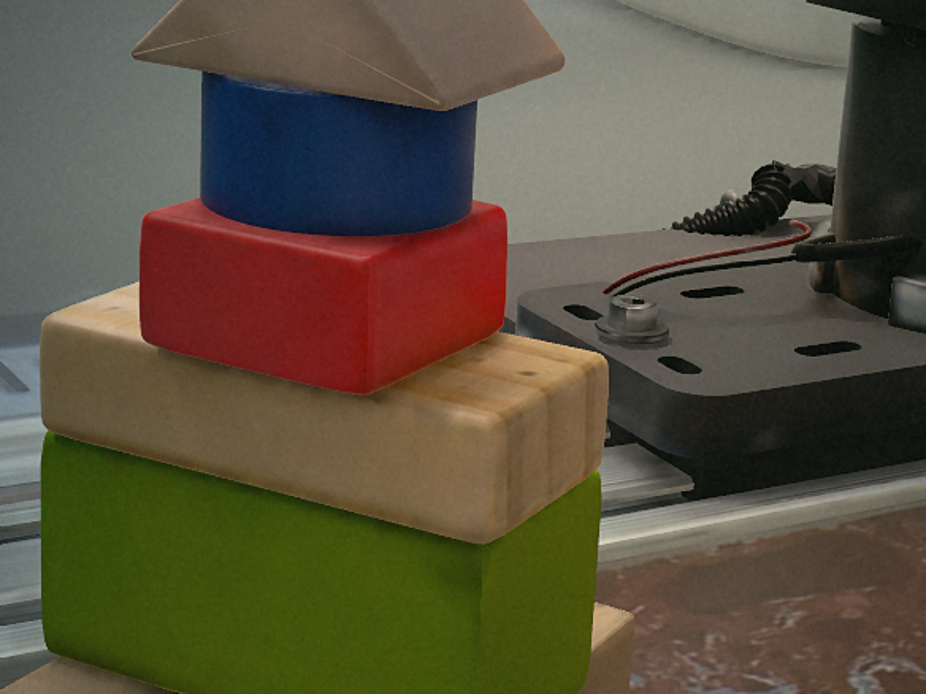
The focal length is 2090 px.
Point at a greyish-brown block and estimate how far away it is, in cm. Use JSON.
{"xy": [390, 41], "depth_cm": 21.2}
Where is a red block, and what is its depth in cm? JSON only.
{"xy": [419, 290], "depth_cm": 22.5}
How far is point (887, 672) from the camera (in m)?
0.333
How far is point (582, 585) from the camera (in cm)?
24.9
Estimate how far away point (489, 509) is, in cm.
22.0
